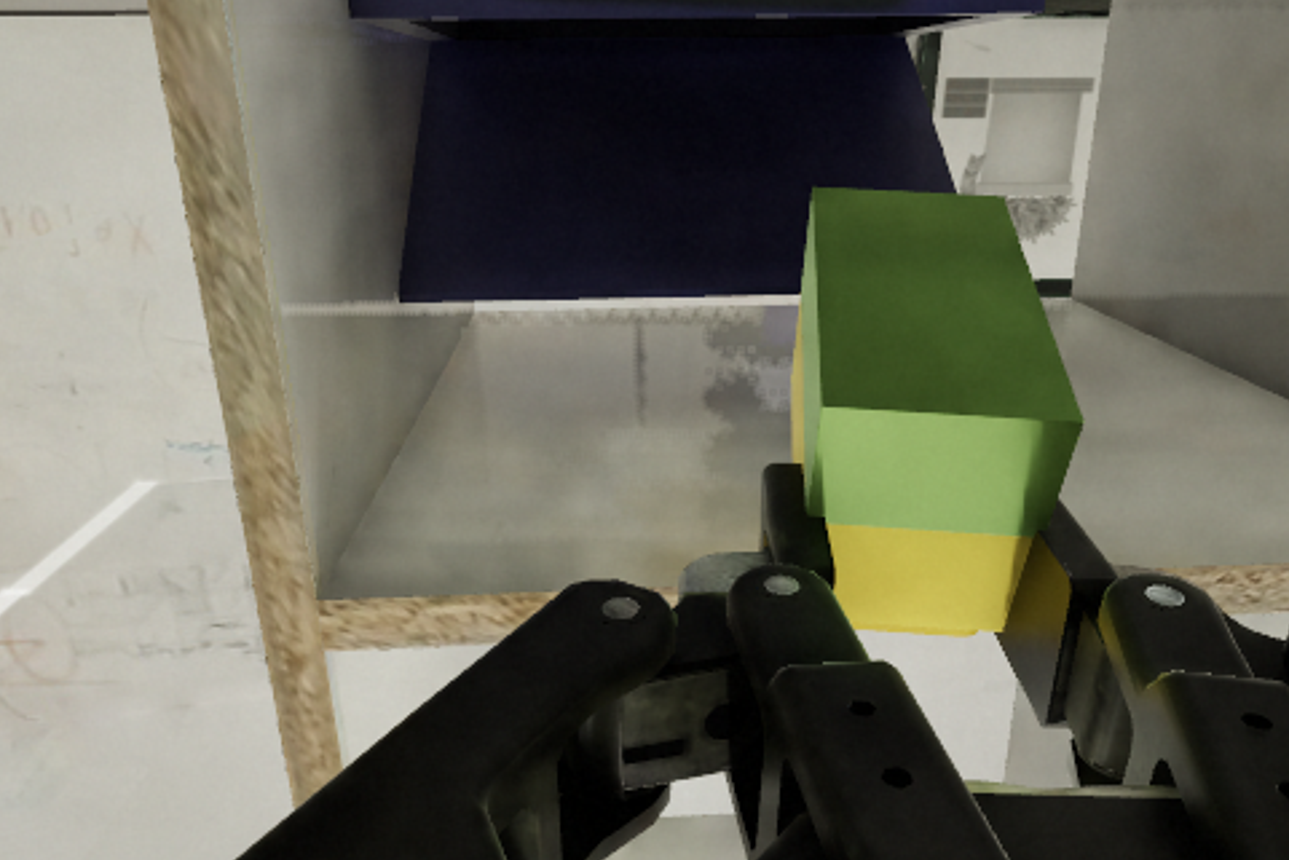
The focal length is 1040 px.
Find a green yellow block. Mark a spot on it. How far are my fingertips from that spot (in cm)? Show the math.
Where the fingertips would meet: at (892, 520), depth ≈ 16.4 cm
Green yellow block: at (888, 424), depth ≈ 13.0 cm
Forward = object depth − fingertip depth = 13.0 − 16.4 = -3.4 cm
Right of the fingertips ≈ -0.8 cm
Down from the fingertips ≈ -1.2 cm
Total distance = √(forward² + right² + down²) = √((-3.4)² + (-0.8)² + (-1.2)²) = 3.7 cm
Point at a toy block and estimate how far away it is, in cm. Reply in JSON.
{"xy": [915, 590], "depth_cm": 14.9}
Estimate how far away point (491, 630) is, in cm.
22.3
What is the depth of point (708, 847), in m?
0.584
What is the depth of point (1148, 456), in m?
0.294
